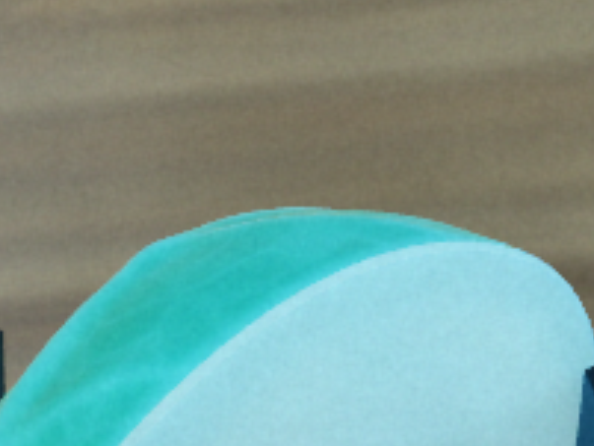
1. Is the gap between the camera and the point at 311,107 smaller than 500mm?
Yes.
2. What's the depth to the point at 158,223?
245mm.
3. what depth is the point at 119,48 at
231mm.
